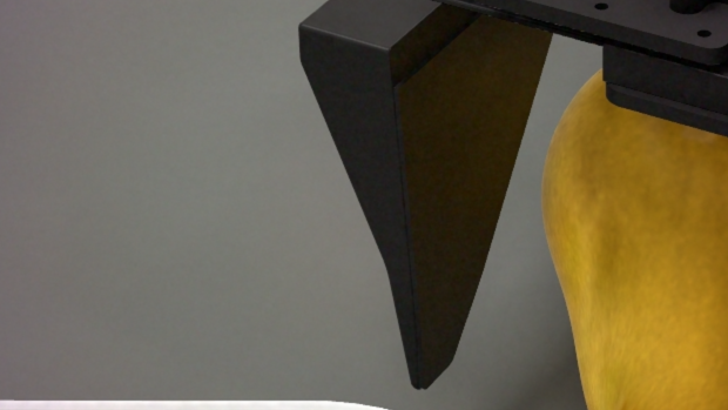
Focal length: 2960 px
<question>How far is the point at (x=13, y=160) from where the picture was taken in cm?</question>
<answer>70.8 cm</answer>
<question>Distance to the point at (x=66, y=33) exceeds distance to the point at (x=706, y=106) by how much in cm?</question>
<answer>23.7 cm</answer>
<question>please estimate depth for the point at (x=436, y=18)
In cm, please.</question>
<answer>55.8 cm</answer>
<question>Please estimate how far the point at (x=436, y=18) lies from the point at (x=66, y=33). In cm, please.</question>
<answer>21.3 cm</answer>
